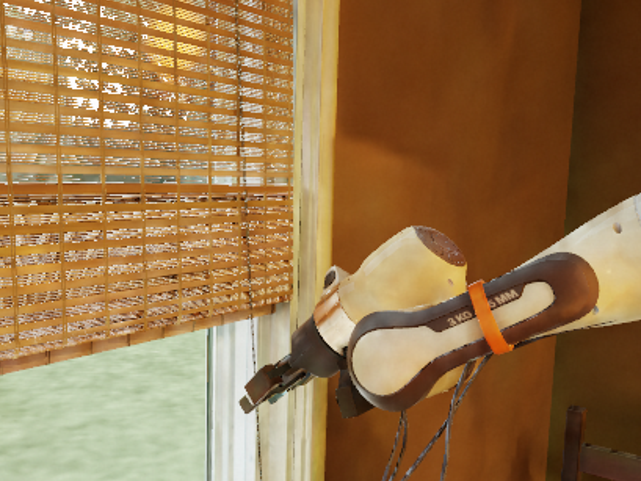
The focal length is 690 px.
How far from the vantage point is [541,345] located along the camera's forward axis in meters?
1.903

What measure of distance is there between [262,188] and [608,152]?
131.1 centimetres

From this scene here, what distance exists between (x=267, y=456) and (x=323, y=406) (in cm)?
11.8

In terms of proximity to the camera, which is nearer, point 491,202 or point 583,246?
point 583,246

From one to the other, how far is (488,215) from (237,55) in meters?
0.818

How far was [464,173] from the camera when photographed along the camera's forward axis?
1.404m

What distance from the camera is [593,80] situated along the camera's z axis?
1.907 metres

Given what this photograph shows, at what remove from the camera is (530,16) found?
162.0 cm

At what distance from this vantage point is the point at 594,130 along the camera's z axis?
191.1 cm

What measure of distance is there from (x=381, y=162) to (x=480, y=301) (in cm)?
55.8

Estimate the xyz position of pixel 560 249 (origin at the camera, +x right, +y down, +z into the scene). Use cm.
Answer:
(21.5, 0.8, 61.2)

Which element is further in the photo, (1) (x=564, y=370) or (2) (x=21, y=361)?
(1) (x=564, y=370)

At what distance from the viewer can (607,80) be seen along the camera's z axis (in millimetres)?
1885

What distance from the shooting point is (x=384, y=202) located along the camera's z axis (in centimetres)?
116.2

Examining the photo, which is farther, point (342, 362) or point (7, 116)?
point (342, 362)

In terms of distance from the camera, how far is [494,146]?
151.5 cm

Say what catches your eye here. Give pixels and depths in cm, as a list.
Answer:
- brown woven blinds (18,281): 66.0 cm

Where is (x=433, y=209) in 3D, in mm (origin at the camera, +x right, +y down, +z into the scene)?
(215, -59, 1306)
